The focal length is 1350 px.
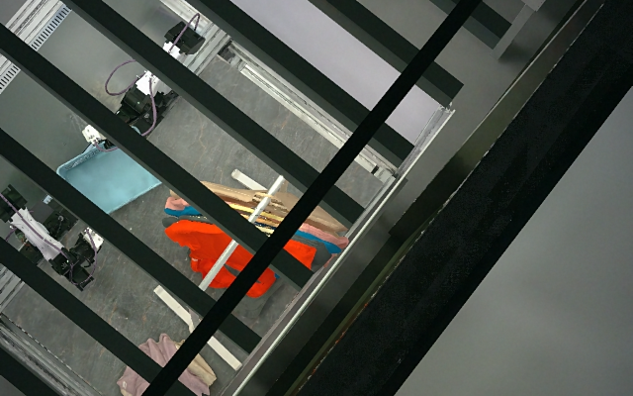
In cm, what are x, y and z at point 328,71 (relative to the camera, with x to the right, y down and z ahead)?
(3.8, -38.9, 415.5)

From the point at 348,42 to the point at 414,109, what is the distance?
28.9 cm

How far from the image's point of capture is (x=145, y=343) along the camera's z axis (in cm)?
437.0

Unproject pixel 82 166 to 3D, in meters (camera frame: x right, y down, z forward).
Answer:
(-0.779, -0.104, 4.488)

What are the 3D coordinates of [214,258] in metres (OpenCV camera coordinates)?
(-0.327, 0.194, 4.305)

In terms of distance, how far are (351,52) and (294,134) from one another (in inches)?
31.27

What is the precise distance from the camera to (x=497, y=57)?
213.01 inches

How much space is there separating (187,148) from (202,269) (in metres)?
0.42

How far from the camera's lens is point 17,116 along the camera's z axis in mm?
4505

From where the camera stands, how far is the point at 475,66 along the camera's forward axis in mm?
5432

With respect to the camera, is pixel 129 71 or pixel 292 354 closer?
pixel 129 71

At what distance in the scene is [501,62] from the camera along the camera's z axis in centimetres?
544.2

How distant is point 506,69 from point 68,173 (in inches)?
75.11

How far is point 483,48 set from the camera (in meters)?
5.45

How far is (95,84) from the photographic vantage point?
4539mm

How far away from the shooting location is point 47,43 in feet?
14.93

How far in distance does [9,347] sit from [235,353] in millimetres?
752

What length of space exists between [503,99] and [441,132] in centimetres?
230.2

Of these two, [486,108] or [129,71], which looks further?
[486,108]

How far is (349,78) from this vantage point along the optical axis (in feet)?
13.32
